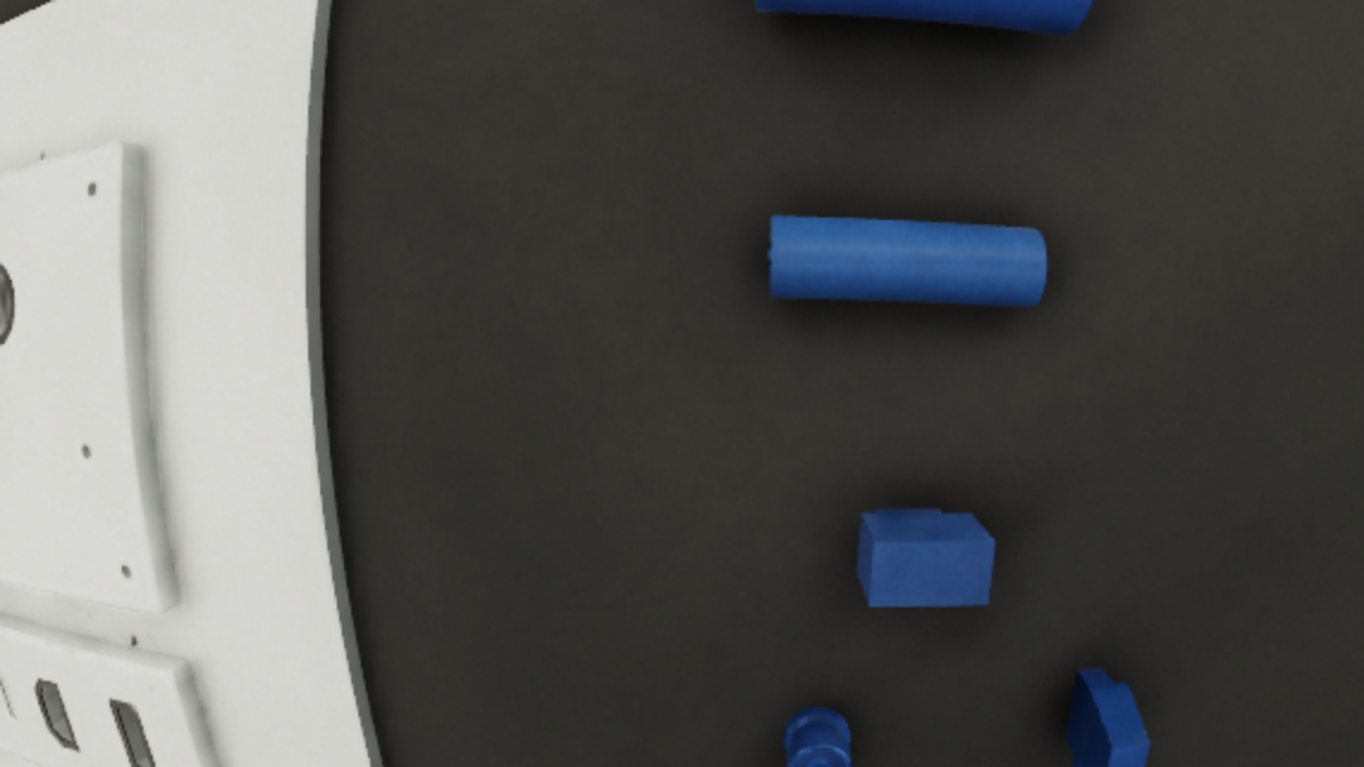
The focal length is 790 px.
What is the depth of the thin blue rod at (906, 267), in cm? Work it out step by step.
Actual size ≈ 1.4 cm
Opposite edges: (905, 300), (908, 220)
Apparent size = √((908 − 905)² + (300 − 220)²) = 80 px
Distance = focal length × actual size / apparent size = 790 × 1.4 / 80 = 13.8 cm
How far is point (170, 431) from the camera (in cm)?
14.6
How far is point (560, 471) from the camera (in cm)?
15.4
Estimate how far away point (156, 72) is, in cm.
13.3
